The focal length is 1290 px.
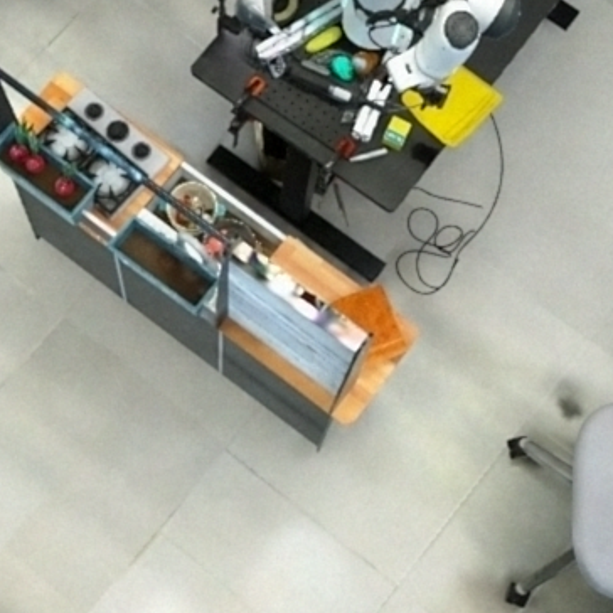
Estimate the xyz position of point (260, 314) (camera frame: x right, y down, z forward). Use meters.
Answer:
(-0.103, 0.017, 2.883)

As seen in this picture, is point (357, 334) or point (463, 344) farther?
point (463, 344)

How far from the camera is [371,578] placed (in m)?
3.515

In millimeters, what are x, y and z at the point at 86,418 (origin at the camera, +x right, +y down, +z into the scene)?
(-617, 314, 3586)

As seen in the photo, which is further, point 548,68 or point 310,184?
point 548,68

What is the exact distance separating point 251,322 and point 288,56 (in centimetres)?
65.3

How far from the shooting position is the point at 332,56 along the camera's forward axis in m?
3.127

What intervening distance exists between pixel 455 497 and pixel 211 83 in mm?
1331

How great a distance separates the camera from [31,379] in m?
3.606

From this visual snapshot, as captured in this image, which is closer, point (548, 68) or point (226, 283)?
point (226, 283)

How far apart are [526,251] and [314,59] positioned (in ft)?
3.360

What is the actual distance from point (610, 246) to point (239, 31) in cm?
134.4

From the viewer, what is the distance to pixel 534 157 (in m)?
3.901

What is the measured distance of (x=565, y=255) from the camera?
3.820 m

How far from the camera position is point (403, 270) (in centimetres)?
377.4

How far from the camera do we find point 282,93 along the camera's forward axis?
3.100 meters

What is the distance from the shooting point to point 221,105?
12.740 feet

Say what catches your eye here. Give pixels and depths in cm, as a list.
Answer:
- empty teal planter box [142, 253]: 299.8 cm
